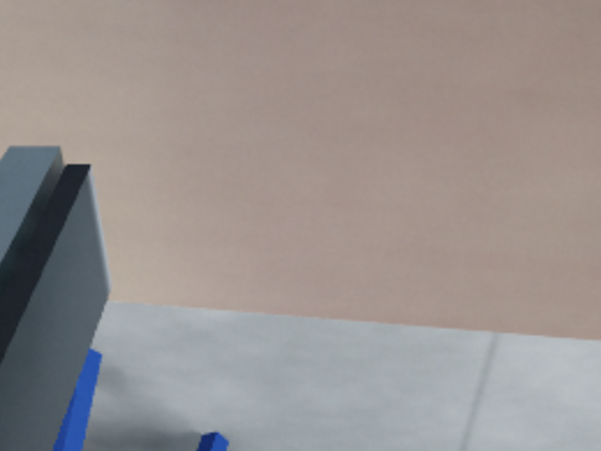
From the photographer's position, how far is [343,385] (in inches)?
79.86

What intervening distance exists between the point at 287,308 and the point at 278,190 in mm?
79

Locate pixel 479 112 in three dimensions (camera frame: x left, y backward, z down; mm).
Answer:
(-64, -415, -40)

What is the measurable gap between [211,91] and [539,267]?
15.9cm

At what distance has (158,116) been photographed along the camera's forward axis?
432 millimetres

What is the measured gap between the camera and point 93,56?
0.411 metres

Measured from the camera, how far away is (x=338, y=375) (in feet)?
6.583

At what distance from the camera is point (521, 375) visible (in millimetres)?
1964

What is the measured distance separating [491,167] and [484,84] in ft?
0.144

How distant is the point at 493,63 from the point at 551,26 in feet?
0.082

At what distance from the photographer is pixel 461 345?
6.258ft

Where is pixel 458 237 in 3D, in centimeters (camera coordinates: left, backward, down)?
(-6.4, -47.2, 0.5)

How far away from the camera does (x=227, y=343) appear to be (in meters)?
1.954

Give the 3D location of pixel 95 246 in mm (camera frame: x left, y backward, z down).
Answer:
(16, -96, 2)

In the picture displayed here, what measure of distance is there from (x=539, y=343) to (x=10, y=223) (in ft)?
6.078

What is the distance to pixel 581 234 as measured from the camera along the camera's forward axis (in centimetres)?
46.4

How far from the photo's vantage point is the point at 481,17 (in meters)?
0.380
